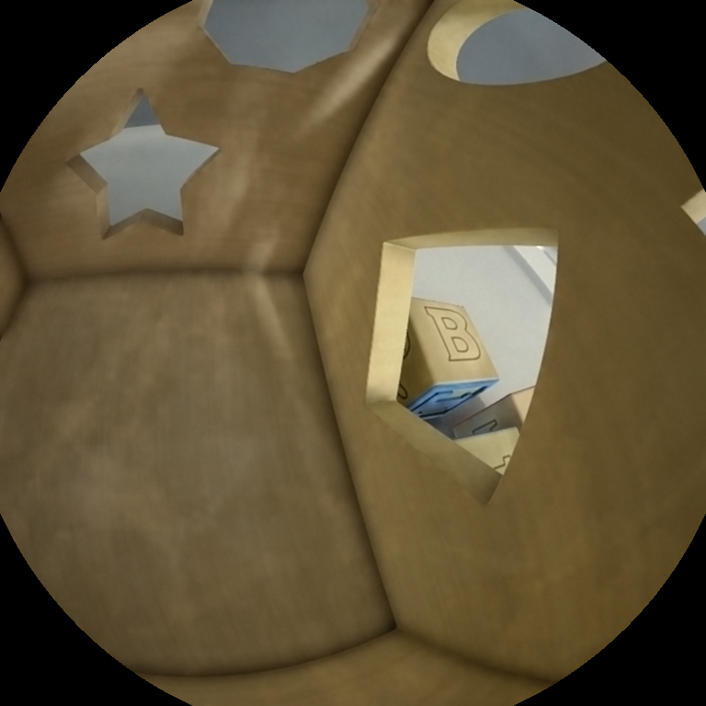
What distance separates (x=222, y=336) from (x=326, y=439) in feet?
0.138

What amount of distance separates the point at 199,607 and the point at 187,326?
2.95 inches

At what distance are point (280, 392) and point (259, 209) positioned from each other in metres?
0.056

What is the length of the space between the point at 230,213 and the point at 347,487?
85 millimetres

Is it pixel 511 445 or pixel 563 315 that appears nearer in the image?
pixel 563 315

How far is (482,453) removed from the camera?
0.182 ft

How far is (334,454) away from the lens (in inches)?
2.62

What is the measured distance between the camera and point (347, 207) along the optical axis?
6.4cm

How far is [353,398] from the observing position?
0.207 ft

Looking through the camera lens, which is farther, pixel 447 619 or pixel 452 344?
pixel 452 344

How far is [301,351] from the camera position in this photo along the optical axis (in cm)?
8.0

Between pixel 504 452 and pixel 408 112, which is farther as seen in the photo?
pixel 504 452

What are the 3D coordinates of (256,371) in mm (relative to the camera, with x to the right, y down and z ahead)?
(-27, 5, 71)

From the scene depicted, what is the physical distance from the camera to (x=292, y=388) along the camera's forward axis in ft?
0.238

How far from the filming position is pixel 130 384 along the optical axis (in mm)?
53

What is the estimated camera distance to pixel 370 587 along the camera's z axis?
1.92 inches

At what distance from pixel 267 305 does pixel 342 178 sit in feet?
0.154

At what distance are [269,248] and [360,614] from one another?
0.371ft

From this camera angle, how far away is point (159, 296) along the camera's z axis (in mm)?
69

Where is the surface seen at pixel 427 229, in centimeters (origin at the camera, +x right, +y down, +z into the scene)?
(1.2, -2.0, 3.9)

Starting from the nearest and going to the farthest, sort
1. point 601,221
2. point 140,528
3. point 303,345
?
point 601,221
point 140,528
point 303,345

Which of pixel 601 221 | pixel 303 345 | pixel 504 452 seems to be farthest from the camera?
pixel 303 345

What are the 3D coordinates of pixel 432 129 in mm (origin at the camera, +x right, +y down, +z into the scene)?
(14, -39, 34)
